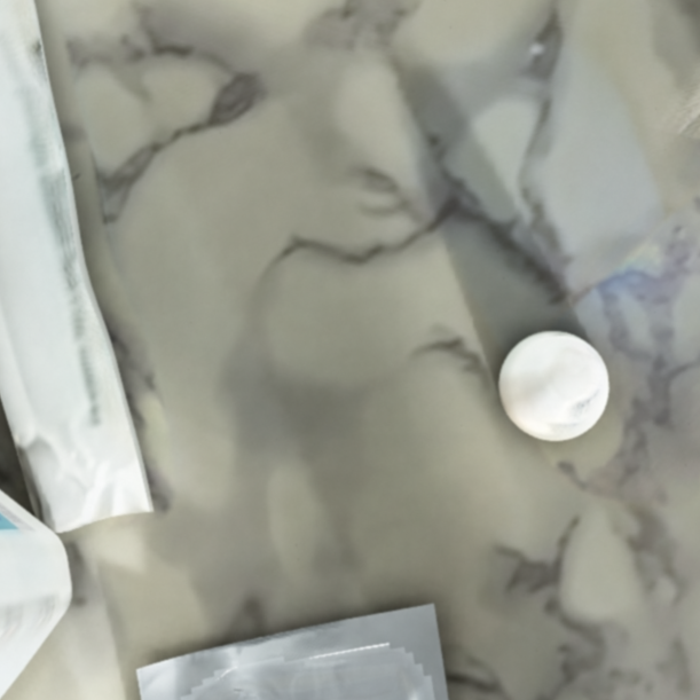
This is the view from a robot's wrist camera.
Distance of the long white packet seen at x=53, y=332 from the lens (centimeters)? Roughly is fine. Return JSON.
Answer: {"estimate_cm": 31}
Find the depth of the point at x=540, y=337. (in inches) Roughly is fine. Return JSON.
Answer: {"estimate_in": 12}
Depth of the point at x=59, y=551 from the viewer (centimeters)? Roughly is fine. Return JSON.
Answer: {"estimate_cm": 29}
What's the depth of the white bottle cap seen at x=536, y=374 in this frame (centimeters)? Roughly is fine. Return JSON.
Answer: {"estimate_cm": 29}
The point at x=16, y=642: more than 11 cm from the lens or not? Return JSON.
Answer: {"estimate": true}
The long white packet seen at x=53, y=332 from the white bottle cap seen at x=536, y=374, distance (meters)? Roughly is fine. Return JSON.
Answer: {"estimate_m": 0.11}
